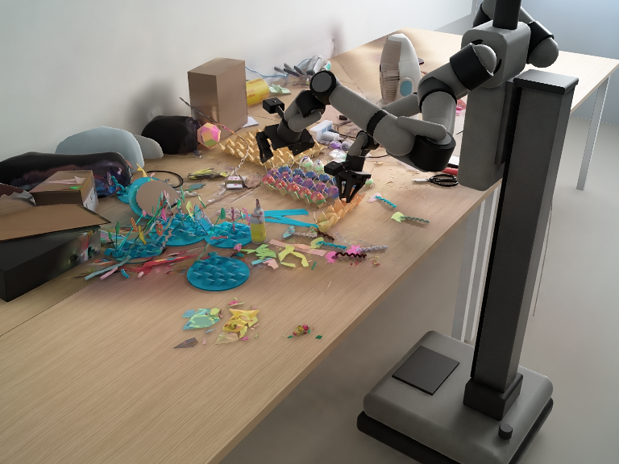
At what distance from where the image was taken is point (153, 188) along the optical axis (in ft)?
6.916

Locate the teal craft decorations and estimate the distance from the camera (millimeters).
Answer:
[238, 229], 2000 millimeters

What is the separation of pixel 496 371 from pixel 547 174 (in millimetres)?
651

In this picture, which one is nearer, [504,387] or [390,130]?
[390,130]

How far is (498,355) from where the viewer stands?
6.732 feet

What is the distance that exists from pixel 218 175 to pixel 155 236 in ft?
1.419

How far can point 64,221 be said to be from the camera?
185.6 centimetres

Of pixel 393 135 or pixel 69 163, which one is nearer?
pixel 393 135

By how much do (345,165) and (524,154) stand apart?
1.700 ft

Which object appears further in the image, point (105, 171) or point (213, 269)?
point (105, 171)

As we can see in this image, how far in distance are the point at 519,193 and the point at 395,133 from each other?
51.1 cm

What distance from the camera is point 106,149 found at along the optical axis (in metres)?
2.287

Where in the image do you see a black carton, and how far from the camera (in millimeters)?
(41, 258), 1726 millimeters

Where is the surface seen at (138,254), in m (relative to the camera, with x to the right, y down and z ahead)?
(-0.461, 0.062, 1.882)

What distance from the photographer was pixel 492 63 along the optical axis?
160.2 cm

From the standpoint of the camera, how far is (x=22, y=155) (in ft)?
7.129

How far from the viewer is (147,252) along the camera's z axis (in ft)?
6.161

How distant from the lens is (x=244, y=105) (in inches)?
107.74

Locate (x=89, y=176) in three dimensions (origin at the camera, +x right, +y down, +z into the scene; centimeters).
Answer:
(-64.5, -16.2, 205.5)
